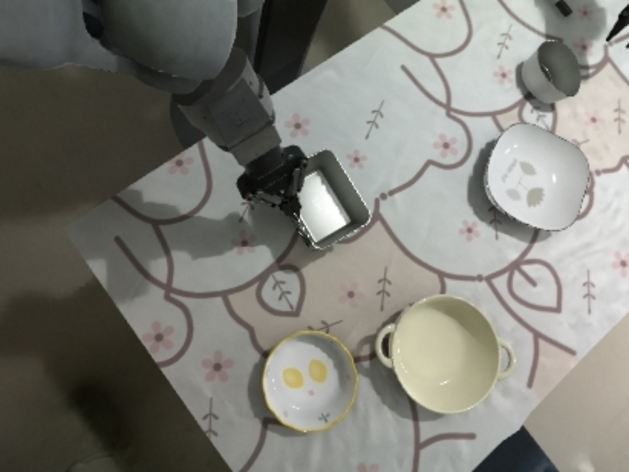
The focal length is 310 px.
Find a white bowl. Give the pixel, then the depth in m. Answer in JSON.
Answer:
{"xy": [305, 382], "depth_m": 0.498}

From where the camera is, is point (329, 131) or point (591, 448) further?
point (591, 448)

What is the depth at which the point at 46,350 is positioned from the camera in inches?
41.91

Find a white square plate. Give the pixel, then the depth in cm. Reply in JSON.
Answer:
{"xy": [528, 189], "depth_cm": 62.2}

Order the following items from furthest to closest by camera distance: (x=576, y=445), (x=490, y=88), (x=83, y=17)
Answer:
(x=576, y=445) > (x=490, y=88) > (x=83, y=17)

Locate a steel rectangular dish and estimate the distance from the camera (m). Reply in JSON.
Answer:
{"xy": [338, 203], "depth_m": 0.516}

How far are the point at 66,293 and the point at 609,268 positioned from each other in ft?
5.177

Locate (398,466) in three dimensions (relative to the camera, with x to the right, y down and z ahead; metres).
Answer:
(0.129, 0.368, 0.509)

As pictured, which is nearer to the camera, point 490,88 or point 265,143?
point 265,143

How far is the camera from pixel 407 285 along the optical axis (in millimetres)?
557

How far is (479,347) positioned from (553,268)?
21.6cm

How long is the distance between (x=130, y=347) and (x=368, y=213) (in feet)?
3.640

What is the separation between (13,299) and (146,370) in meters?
0.567

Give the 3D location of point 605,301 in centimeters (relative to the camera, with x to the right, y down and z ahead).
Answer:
(52.2, 11.9, 61.9)

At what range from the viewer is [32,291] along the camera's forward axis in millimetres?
1084

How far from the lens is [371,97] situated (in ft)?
1.972

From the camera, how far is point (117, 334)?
1.116 m

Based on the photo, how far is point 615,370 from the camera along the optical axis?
1457 mm

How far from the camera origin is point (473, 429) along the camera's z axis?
0.540 metres

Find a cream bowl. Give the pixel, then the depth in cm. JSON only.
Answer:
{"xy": [441, 345], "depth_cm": 54.5}

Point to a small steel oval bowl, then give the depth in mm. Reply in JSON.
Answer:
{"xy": [548, 72], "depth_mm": 676}

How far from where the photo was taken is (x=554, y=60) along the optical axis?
0.662m
